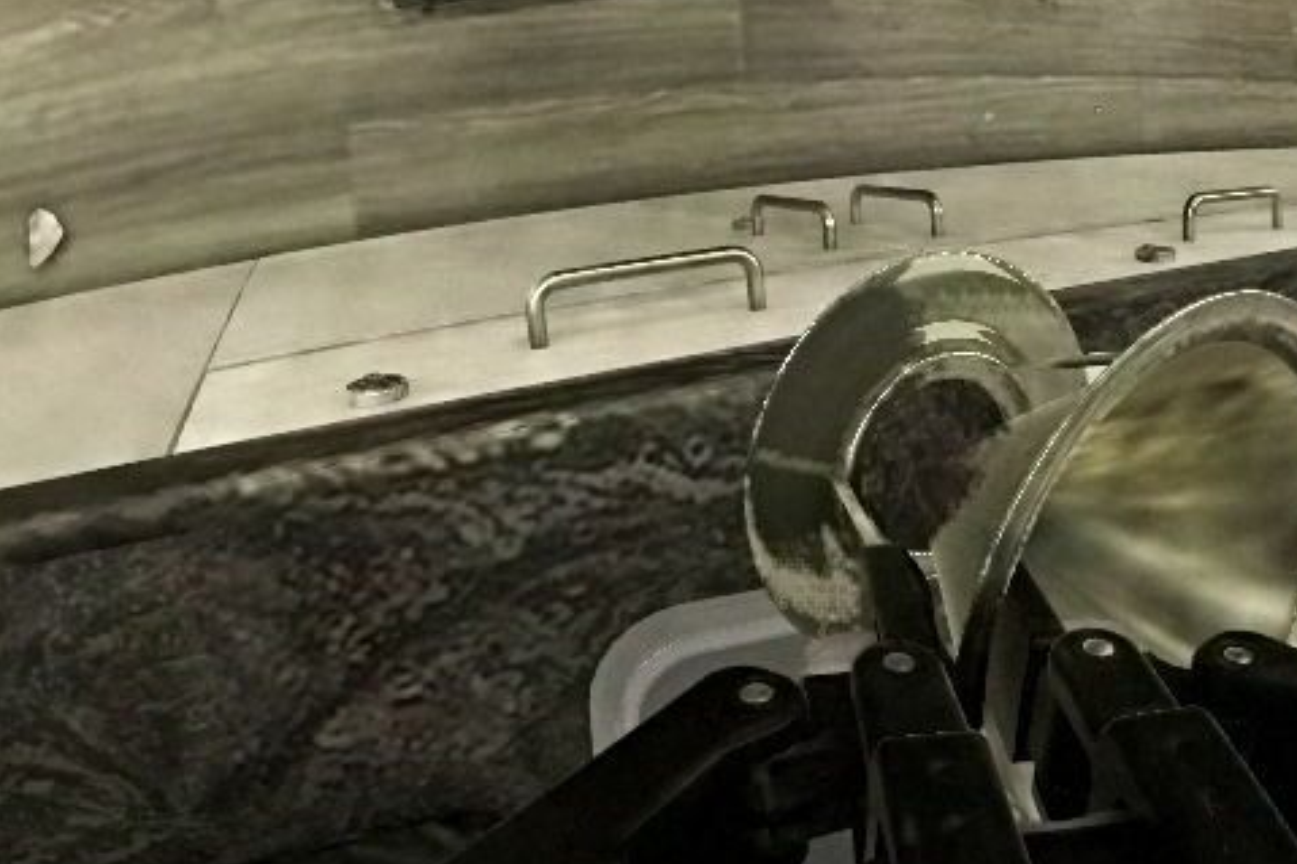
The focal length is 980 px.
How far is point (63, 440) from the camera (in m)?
0.312
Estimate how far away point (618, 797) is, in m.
0.094
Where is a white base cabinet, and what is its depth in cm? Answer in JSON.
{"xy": [404, 299], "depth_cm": 54.1}
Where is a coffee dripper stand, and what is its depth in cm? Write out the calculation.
Position in the image: (862, 353)
Edges: (754, 562), (1026, 273)
Apparent span = √((1026 - 754)² + (562 - 273)²) = 397 px
Physical span ≈ 9.2 cm
Depth = focal length · physical span / apparent span = 980 · 9.2 / 397 = 22.7 cm
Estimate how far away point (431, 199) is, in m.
1.058
